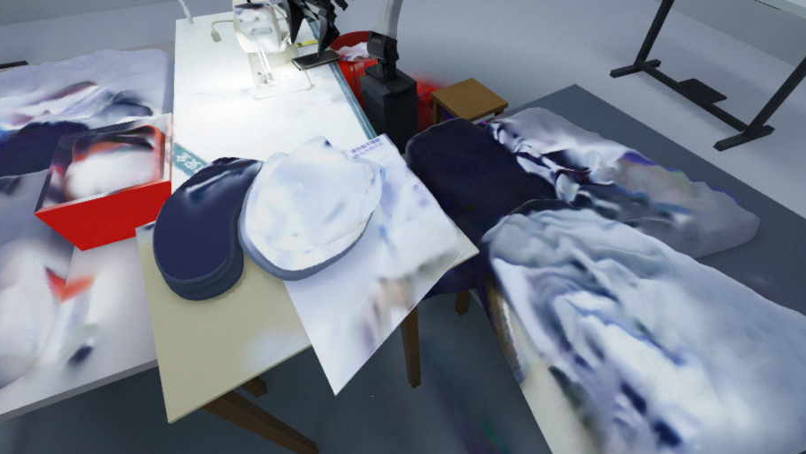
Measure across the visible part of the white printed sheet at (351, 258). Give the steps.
Physical span ~ 42.5 cm
Endpoints: (299, 317), (421, 180)
Span in pixels = sqrt((421 - 299)**2 + (317 - 180)**2) = 183 px
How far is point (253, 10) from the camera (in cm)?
102.0
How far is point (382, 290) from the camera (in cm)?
70.2
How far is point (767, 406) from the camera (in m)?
0.640
